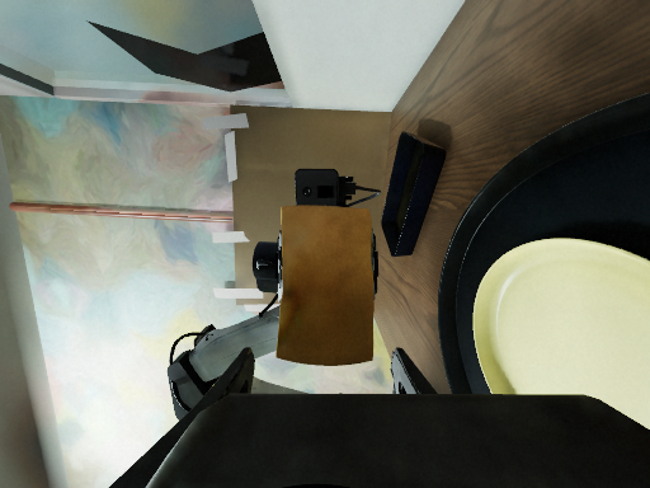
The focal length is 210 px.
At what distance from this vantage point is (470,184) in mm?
324

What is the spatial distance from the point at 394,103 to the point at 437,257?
1.986ft

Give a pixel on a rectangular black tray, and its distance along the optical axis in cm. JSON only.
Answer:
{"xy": [405, 228], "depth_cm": 47.6}

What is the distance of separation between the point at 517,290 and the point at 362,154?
2.377 ft

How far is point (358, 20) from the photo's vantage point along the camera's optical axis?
416 mm

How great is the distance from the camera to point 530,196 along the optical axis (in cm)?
22.2

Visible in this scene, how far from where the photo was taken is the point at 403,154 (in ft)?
1.822

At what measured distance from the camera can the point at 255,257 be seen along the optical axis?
0.286 m

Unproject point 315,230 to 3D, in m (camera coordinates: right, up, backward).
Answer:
(-0.006, 0.008, -0.128)

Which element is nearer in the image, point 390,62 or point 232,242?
point 390,62

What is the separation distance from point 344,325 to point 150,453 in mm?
87

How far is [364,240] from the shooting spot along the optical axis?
127 mm

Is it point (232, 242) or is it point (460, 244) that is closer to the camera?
point (460, 244)

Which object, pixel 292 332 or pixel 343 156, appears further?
pixel 343 156

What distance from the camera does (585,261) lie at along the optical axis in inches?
6.63

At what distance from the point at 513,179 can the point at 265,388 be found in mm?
469

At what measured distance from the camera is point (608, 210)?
159mm

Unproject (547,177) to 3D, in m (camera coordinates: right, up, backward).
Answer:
(0.213, 0.064, -0.205)
